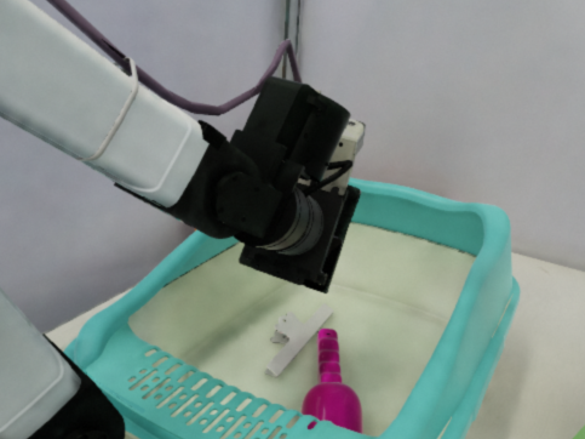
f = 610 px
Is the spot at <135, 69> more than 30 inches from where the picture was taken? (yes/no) No.
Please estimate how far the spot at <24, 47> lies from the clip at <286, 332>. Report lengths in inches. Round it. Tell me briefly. ~19 inches
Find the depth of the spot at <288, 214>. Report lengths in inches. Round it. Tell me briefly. About 17 inches from the camera.
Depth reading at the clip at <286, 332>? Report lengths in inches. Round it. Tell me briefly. Roughly 28 inches.
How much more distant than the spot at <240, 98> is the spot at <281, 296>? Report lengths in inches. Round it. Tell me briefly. Around 15 inches deeper.
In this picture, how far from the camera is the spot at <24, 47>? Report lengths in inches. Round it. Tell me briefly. Estimated at 11 inches.
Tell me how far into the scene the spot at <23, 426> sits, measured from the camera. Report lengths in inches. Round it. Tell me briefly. Roughly 13 inches.
